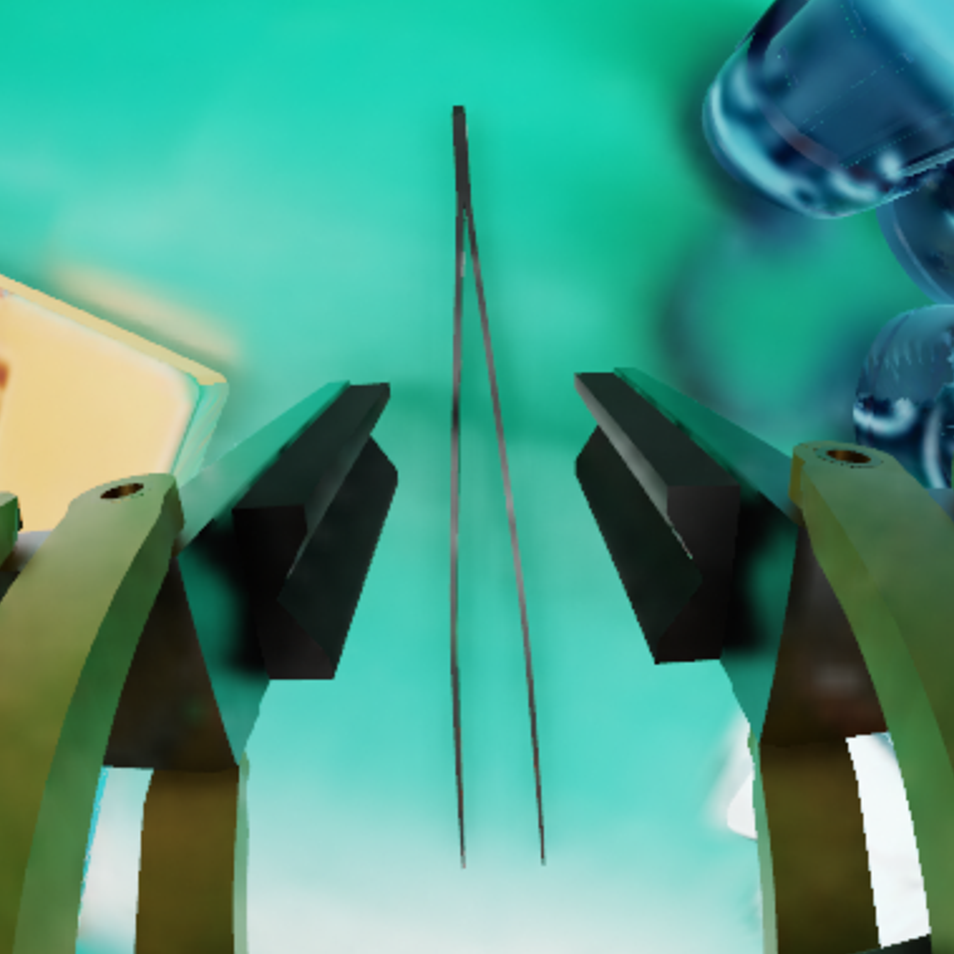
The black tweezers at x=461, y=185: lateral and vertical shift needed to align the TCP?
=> Left 0.4 centimetres and up 4.8 centimetres.
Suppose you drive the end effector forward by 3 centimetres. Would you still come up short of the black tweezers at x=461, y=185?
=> No.
